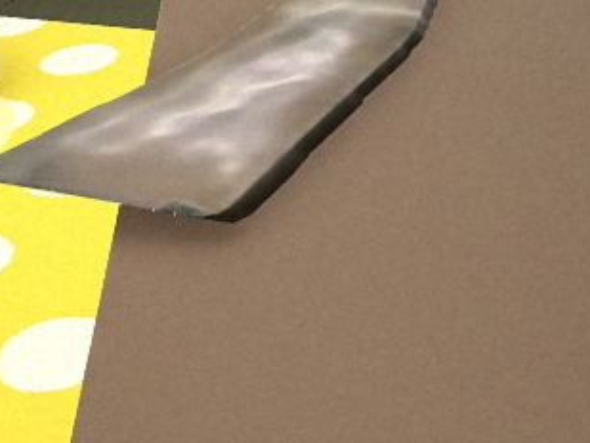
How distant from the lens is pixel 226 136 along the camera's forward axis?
0.14 metres

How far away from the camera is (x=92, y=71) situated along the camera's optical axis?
378 millimetres

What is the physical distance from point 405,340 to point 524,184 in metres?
0.03

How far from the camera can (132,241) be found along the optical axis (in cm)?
13.6

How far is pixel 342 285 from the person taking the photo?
0.12 metres

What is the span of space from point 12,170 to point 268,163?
0.03m

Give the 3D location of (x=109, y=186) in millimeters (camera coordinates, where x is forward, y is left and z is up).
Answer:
(136, 21, 4)

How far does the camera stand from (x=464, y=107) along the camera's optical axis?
15.8cm

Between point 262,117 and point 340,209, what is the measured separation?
20 mm

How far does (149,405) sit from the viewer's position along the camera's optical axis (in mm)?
109

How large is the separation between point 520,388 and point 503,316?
11mm

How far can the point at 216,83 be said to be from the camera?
15.9cm

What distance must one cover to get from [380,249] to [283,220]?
1.4 centimetres

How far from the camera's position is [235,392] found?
11.0 cm

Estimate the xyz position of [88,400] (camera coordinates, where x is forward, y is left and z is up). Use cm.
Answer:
(11.1, 2.0, -1.7)

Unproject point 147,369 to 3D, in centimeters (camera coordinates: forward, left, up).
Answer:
(11.4, 1.4, -1.5)

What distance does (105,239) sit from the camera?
284 millimetres

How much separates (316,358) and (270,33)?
0.07 meters
